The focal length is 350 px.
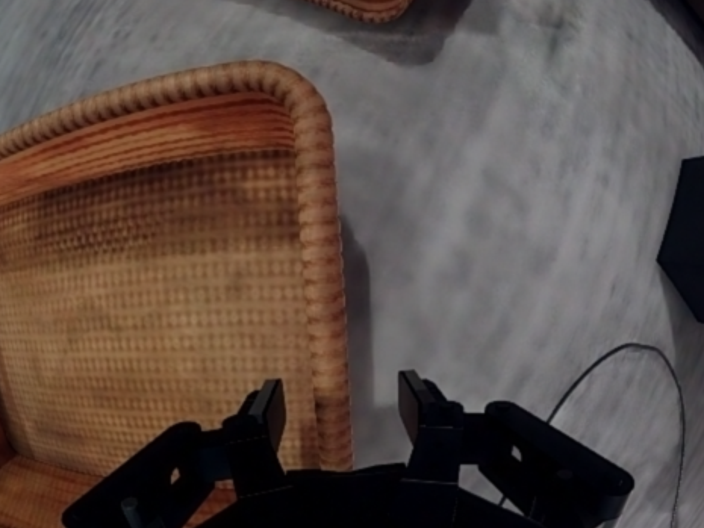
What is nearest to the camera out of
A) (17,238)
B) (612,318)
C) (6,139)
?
(6,139)

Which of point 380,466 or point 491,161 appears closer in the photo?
point 380,466

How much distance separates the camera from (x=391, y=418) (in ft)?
0.84

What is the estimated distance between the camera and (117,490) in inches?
2.31

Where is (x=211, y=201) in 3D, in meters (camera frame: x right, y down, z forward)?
(-0.099, -0.045, 0.231)

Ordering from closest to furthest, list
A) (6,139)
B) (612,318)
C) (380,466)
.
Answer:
(380,466)
(6,139)
(612,318)

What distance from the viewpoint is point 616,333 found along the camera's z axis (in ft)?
0.89

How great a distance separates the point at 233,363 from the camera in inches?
9.38

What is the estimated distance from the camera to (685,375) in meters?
0.29

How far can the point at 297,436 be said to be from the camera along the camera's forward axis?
24.4cm

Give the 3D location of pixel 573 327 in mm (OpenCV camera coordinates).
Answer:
(199, 52, 267)

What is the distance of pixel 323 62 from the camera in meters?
0.24

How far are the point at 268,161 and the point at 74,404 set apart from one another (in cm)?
27.4

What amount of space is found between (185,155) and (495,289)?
25.2 centimetres

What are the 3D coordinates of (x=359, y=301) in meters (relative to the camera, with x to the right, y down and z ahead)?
(0.005, 0.027, 0.250)

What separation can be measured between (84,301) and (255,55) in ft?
0.79

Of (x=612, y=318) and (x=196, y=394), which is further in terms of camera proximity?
(x=612, y=318)

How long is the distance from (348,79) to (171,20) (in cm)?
17.0

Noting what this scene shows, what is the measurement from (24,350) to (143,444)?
15.2cm

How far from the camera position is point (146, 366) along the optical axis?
232mm

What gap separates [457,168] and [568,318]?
0.16m

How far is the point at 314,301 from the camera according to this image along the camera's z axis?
0.400ft

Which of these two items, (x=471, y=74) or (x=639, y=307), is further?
(x=639, y=307)
